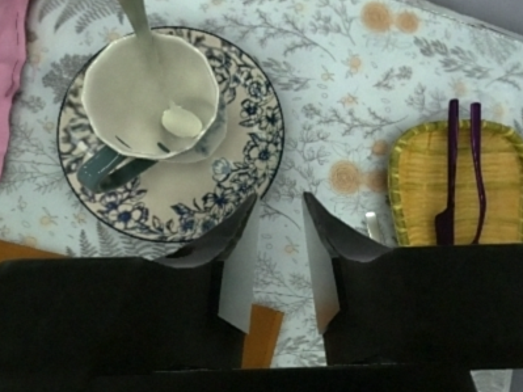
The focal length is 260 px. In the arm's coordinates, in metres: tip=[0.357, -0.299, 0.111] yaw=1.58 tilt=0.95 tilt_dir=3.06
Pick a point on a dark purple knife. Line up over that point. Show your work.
Dark purple knife: at (445, 235)
Where the gripper would land: (268, 184)
Gap right in the image ~ 0.192 m
Gap up in the image ~ -0.063 m
Image right, in the arm's axes = (cos(yaw), sin(yaw)) = (cos(1.58), sin(1.58)) = (-0.009, 1.000)
Image up, in the arm's axes = (-sin(yaw), cos(yaw)) = (-1.000, -0.009)
Move = gap right * image right + gap up * image up = 0.192 * (-0.009, 1.000) + (-0.063) * (-1.000, -0.009) = (0.061, 0.193) m
Target = tip + move = (0.357, -0.299) + (0.061, 0.193) = (0.418, -0.106) m
Length of the move = sqrt(0.061**2 + 0.193**2) = 0.202 m
Lined up before the move (within 0.02 m)? 0.202 >= 0.02, so no
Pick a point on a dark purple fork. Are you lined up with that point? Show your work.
Dark purple fork: at (483, 198)
Where the gripper would land: (268, 184)
Gap right in the image ~ 0.227 m
Gap up in the image ~ -0.023 m
Image right, in the arm's axes = (cos(yaw), sin(yaw)) = (cos(1.58), sin(1.58)) = (-0.009, 1.000)
Image up, in the arm's axes = (-sin(yaw), cos(yaw)) = (-1.000, -0.009)
Move = gap right * image right + gap up * image up = 0.227 * (-0.009, 1.000) + (-0.023) * (-1.000, -0.009) = (0.021, 0.227) m
Target = tip + move = (0.357, -0.299) + (0.021, 0.227) = (0.378, -0.072) m
Length of the move = sqrt(0.021**2 + 0.227**2) = 0.228 m
Lined up (within 0.02 m)? 0.228 >= 0.02, so no
